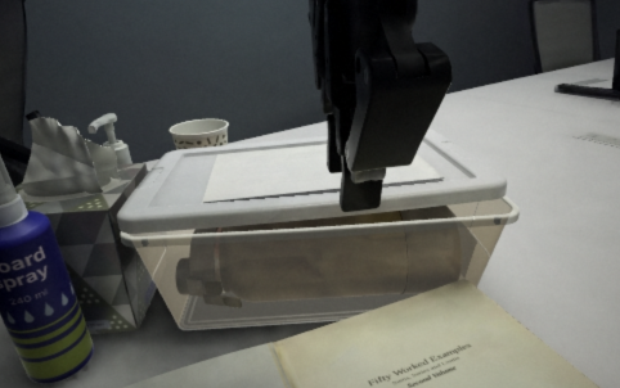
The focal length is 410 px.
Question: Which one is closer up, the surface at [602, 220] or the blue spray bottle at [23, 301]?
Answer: blue spray bottle at [23, 301]

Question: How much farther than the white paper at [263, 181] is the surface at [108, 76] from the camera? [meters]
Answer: 1.243

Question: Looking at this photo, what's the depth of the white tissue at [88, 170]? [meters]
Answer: 0.356

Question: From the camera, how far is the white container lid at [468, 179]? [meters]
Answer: 0.354

